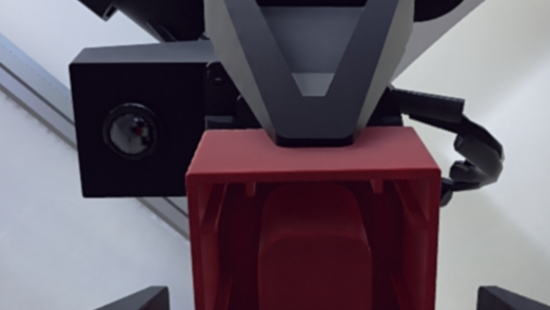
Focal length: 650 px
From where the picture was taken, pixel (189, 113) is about 8 in away.
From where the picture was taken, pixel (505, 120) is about 25 in away.
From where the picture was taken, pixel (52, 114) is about 53 in away.
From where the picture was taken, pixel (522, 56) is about 28 in away.
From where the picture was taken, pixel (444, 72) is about 34 in away.
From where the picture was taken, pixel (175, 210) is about 56 in away.
